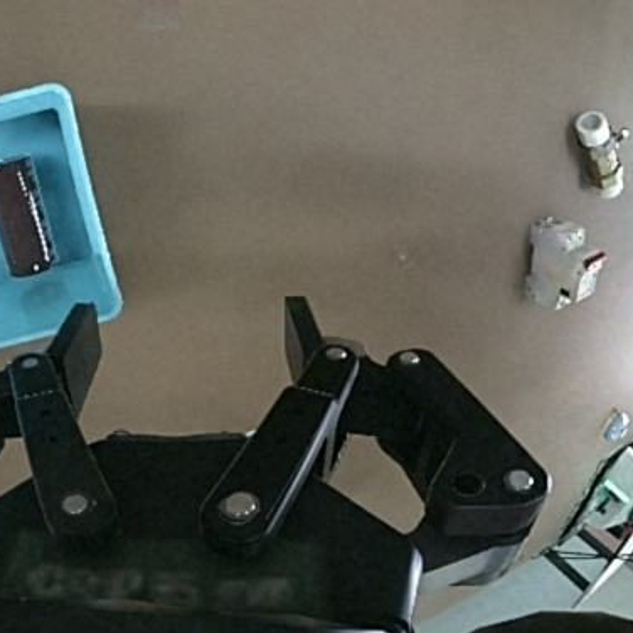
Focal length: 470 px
please estimate depth for the dark brown capacitor at (10, 209)
Round it. 19 cm
Checking: how far is the white circuit breaker at (566, 271) from the spot at (352, 12)? Round it. 30 cm
Distance, the dark brown capacitor at (10, 209) to the spot at (169, 411)? Round it. 18 cm
Tell me how much more distant the white circuit breaker at (566, 271) is than the spot at (322, 21). Round it. 15 cm
distance from the spot at (322, 21) to the spot at (573, 145)? Round it. 32 cm
